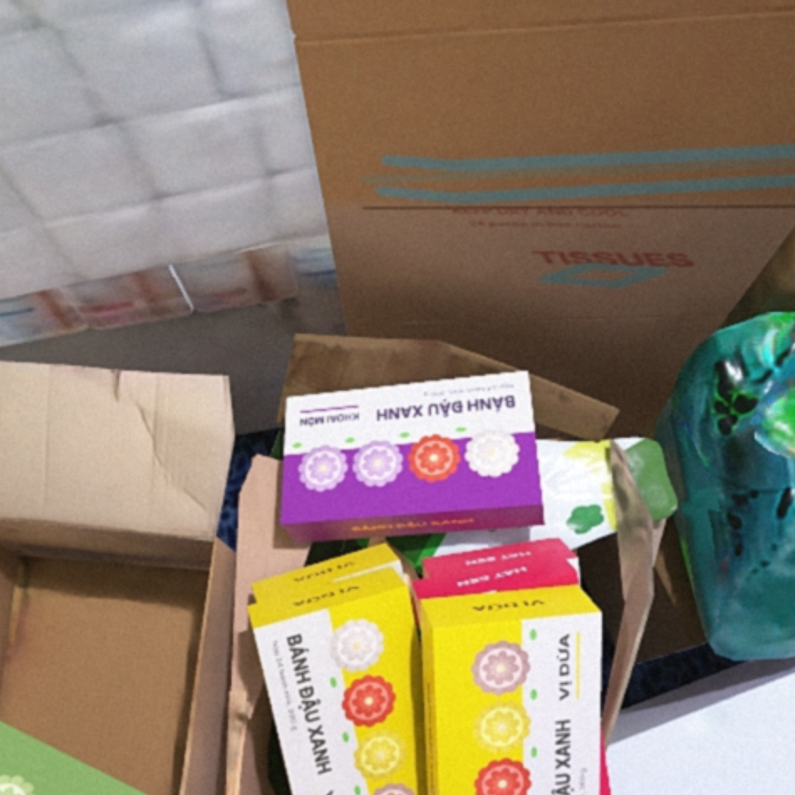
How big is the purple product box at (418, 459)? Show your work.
Real span ≈ 23.3 cm
Opposite edges: (283, 475), (536, 447)
Apparent span = √((536 - 283)² + (475 - 447)²) = 255 px
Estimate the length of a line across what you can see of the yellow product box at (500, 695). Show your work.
Real span ≈ 13.9 cm
Opposite edges: (424, 695), (600, 695)
Apparent span = 600 - 424 = 176 px
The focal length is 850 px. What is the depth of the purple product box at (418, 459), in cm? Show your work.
Depth = focal length × real span / apparent span = 850 × 23.3 / 255 = 77.7 cm
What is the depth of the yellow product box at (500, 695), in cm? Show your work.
Depth = focal length × real span / apparent span = 850 × 13.9 / 176 = 67.1 cm
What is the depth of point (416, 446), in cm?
78.1
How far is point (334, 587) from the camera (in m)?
0.743
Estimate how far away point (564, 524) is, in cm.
81.2
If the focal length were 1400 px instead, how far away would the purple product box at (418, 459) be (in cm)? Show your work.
Depth = focal length × real span / apparent span = 1400 × 23.3 / 255 = 127.9 cm
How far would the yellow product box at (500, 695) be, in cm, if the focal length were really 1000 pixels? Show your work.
Depth = focal length × real span / apparent span = 1000 × 13.9 / 176 = 79.0 cm
